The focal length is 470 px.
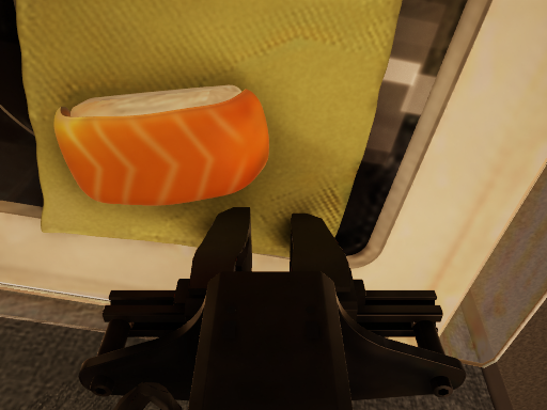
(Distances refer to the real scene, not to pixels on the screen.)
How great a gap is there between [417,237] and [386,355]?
0.261 feet

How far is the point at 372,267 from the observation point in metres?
0.20

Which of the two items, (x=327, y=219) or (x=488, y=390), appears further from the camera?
(x=488, y=390)

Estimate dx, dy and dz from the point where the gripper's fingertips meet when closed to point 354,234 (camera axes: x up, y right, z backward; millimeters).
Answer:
(-3, 32, -4)

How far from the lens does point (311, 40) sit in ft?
0.44

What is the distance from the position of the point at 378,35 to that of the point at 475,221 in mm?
87

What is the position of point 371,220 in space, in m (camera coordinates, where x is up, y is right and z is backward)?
(-0.006, 0.037, -0.176)

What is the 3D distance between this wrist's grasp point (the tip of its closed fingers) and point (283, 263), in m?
0.03

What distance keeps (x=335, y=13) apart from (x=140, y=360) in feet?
0.35

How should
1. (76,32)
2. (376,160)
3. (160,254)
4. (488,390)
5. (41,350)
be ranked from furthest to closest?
(488,390), (41,350), (160,254), (376,160), (76,32)

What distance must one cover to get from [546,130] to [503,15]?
0.04 metres

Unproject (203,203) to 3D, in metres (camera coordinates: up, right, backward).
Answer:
(0.001, -0.025, -0.169)

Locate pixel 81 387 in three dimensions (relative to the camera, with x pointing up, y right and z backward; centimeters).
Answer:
(-12.9, -13.6, -32.9)

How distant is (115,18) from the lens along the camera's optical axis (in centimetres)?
13.2

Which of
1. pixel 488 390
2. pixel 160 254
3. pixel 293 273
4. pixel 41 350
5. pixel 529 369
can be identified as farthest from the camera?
pixel 529 369

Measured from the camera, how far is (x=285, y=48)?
135 millimetres

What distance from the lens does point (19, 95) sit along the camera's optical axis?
151 mm

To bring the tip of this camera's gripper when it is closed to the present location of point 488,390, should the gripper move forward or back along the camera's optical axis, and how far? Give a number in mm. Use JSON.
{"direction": "forward", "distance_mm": 211}

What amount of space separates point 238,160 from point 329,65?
0.129 feet

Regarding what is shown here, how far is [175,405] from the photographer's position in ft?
0.32

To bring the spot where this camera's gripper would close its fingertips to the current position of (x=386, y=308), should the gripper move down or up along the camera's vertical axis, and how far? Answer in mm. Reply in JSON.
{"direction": "down", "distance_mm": 22}

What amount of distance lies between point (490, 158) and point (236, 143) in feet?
0.31

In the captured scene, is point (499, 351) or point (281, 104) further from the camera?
point (499, 351)

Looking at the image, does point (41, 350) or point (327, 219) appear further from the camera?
point (41, 350)

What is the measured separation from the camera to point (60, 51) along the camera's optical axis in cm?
13.8

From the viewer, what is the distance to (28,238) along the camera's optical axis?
19.3 centimetres

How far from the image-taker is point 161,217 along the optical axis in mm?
174
